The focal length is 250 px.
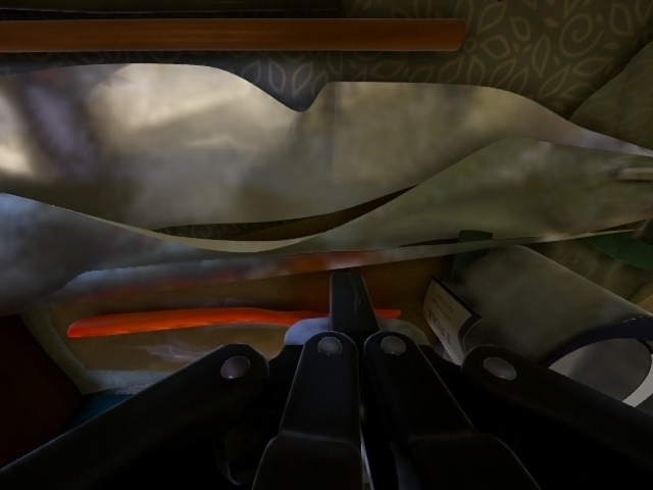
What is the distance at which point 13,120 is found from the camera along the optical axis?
0.09 m

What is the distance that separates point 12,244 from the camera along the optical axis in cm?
6.8

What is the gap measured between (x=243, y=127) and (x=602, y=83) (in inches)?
5.16

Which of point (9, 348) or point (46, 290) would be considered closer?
point (46, 290)

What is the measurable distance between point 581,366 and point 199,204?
16.7 cm

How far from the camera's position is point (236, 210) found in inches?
4.12

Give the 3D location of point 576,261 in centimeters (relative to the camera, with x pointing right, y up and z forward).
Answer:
(11.6, -0.8, 11.6)

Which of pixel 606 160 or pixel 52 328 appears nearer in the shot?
pixel 606 160

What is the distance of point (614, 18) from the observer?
0.08 meters

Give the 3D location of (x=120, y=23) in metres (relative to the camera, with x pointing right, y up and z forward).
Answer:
(-0.061, 0.066, 0.074)

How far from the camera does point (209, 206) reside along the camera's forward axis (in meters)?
0.10

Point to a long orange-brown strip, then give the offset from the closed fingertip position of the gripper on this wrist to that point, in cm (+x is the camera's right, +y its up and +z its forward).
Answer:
[343,29], offset (-0.2, 8.4, -2.4)

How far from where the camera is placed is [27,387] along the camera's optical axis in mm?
132

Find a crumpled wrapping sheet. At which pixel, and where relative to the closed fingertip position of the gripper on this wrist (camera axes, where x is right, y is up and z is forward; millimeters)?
(83, 204), offset (-107, 37, 5)

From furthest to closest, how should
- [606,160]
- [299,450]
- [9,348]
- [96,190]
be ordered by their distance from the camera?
1. [9,348]
2. [96,190]
3. [606,160]
4. [299,450]

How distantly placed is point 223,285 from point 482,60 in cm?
13.9

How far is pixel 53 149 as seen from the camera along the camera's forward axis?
0.09 m

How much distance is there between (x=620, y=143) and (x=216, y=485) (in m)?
0.15

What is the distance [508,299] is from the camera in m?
0.09

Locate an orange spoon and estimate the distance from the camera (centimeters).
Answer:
(200,314), 11.5 centimeters
